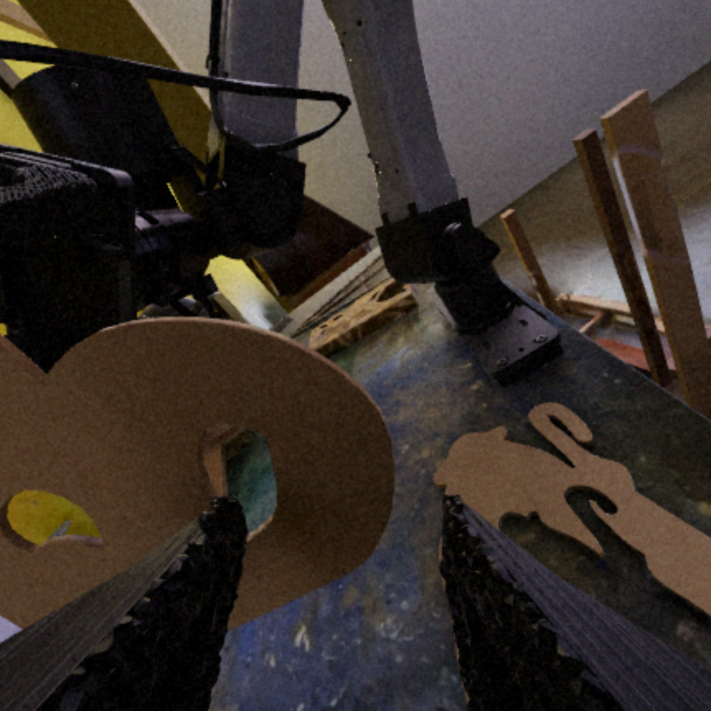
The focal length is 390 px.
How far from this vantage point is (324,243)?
3.889 feet

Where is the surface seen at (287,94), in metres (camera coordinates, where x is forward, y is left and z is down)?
(0.221, 0.037, -0.139)

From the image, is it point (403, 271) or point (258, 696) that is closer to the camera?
point (258, 696)

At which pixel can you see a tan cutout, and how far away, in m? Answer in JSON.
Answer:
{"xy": [665, 538], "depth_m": 0.222}

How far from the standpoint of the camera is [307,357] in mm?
93

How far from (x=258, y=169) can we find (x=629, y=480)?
317 mm

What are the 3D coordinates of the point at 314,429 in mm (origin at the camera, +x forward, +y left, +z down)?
(100, 11, 19)

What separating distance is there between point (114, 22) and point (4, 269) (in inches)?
48.16

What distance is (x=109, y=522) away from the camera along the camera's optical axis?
11.6cm

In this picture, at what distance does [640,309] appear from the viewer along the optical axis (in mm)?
1080

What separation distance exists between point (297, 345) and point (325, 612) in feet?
1.028

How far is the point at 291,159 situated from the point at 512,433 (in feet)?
0.918

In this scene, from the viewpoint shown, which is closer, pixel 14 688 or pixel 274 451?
pixel 14 688

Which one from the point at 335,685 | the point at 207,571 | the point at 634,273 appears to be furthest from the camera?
the point at 634,273

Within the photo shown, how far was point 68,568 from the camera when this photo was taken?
12.5cm

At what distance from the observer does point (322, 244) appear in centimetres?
118.5

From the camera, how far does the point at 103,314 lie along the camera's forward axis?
173 millimetres

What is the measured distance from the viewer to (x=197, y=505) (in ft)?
0.367
